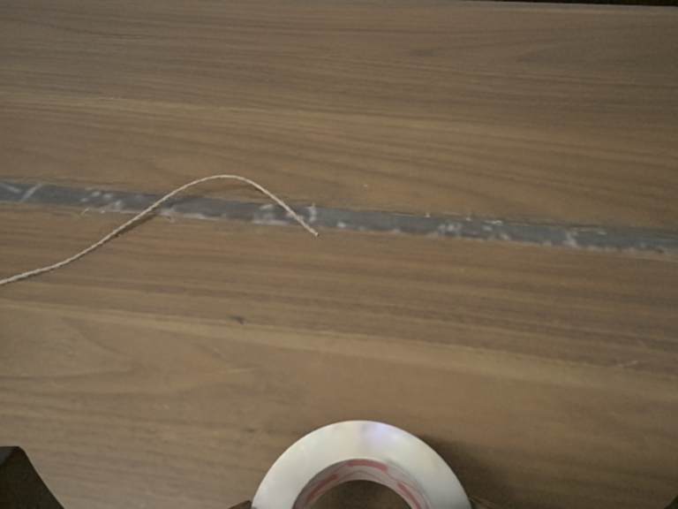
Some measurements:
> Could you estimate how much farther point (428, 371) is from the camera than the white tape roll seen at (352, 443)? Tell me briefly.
Roughly 2.7 inches farther from the camera.
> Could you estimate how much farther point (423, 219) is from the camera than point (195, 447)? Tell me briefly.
Roughly 2.7 inches farther from the camera.
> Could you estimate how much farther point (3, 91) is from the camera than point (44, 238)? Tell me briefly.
Roughly 3.6 inches farther from the camera.
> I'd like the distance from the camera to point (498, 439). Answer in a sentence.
The camera is 7.7 inches from point (498, 439).
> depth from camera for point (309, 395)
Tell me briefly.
Around 8.3 inches.
